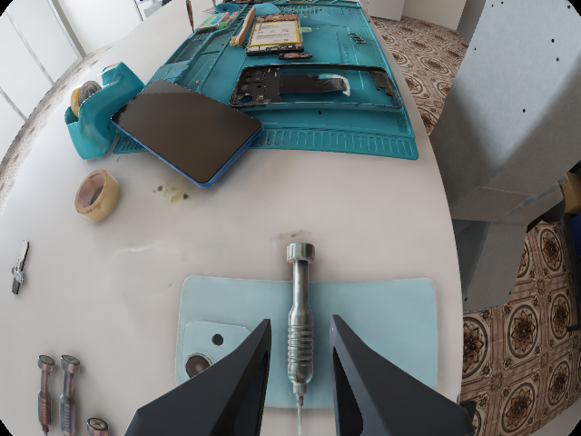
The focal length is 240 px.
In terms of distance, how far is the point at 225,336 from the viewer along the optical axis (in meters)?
0.130

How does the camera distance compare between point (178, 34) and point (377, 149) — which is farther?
point (178, 34)

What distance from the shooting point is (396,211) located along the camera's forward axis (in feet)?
0.538

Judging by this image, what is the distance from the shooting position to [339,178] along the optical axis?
17.7cm

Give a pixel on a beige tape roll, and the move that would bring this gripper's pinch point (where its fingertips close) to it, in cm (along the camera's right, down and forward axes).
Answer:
[102, 204], offset (-16.4, -6.2, 5.7)

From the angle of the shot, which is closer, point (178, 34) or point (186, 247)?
point (186, 247)

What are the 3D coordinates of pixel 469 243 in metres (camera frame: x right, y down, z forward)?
(0.457, 0.066, 0.502)

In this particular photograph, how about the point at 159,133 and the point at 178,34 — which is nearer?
the point at 159,133

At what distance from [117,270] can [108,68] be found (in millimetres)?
247

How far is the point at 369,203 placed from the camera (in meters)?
0.167

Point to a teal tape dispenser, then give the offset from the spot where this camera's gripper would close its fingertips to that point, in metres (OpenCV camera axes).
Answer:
(103,104), offset (-0.207, -0.174, 0.083)

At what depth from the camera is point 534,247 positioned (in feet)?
2.816

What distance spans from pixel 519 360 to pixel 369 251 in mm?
1314

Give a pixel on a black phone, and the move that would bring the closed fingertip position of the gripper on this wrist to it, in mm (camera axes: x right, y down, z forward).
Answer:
(211, 134), offset (-69, -118, 78)

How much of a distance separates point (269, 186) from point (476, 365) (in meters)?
1.137

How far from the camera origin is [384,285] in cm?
14.0

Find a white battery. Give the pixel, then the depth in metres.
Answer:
(286, 36), 0.264 metres

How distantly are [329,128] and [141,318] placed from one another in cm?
20.8

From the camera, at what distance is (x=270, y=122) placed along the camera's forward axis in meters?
0.202

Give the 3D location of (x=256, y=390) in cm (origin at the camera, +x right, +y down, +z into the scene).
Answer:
(-1.4, 7.0, 8.1)

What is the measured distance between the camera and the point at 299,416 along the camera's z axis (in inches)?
4.06
